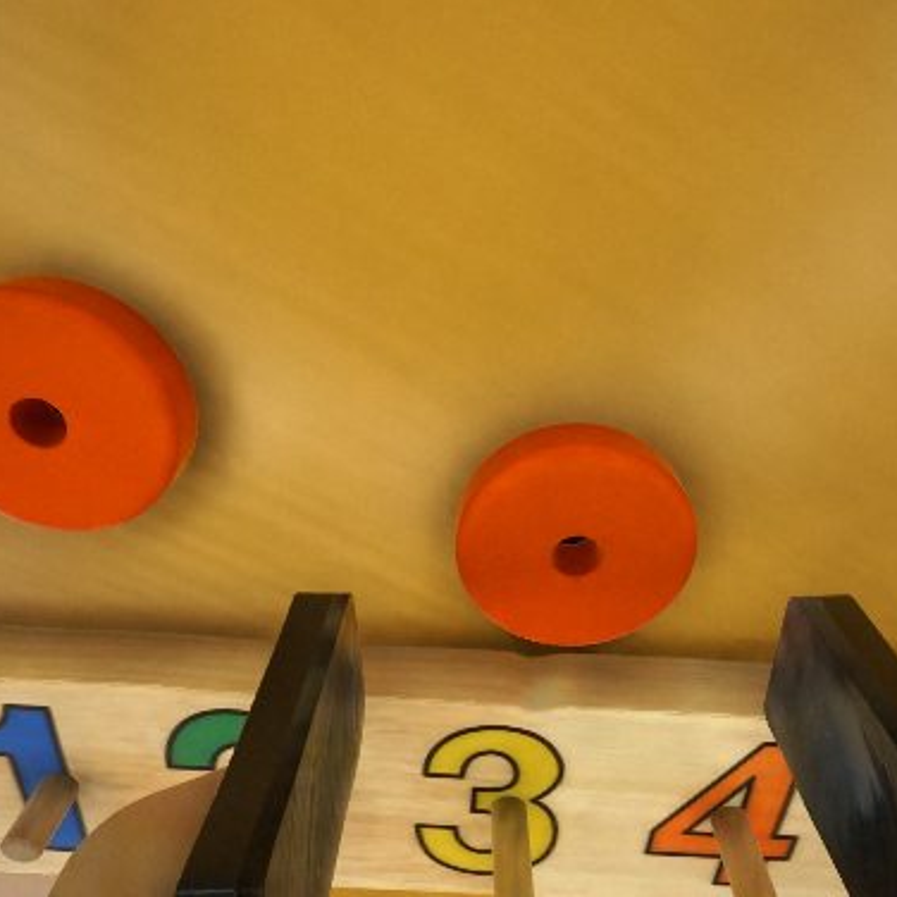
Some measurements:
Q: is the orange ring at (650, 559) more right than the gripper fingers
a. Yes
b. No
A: a.
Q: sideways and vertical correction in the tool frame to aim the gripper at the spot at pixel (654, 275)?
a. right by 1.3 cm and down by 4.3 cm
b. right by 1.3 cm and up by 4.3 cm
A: b.
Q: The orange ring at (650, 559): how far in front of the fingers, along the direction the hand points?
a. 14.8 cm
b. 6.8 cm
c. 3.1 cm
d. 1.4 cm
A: d.
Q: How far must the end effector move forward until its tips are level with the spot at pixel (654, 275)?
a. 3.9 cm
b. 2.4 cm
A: b.
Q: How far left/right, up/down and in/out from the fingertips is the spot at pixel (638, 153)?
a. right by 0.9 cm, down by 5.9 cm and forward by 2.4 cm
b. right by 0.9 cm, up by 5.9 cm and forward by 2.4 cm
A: b.
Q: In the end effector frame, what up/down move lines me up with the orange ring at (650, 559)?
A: Up by 0.2 cm.
